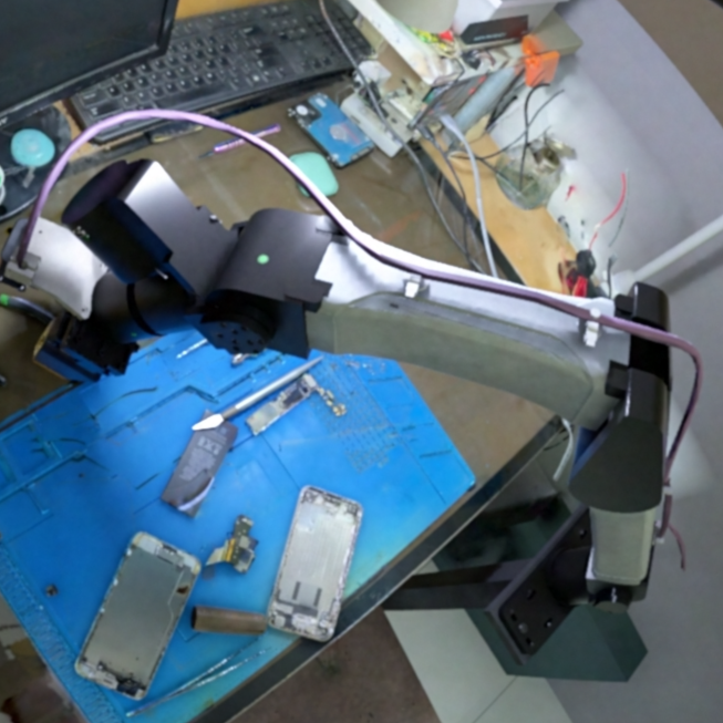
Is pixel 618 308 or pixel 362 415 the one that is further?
pixel 362 415

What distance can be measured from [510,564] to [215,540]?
0.414 meters

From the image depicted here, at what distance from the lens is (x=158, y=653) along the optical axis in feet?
1.579

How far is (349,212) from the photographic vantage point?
748mm

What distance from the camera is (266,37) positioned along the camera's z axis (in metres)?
0.770

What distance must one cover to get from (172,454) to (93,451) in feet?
0.234

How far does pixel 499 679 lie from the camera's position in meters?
1.447

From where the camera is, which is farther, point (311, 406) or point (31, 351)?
point (311, 406)

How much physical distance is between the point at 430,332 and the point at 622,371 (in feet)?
0.351

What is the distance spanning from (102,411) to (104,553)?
0.127m

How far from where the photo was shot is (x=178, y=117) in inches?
16.68

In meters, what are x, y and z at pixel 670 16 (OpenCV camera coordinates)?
(0.391, -0.411, 0.648)

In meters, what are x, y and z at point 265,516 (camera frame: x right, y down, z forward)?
(-0.086, 0.142, 0.572)

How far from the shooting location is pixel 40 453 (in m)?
0.498

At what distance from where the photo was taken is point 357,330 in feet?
1.179

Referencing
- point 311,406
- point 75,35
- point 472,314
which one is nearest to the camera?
point 472,314

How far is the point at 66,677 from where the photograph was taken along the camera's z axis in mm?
444
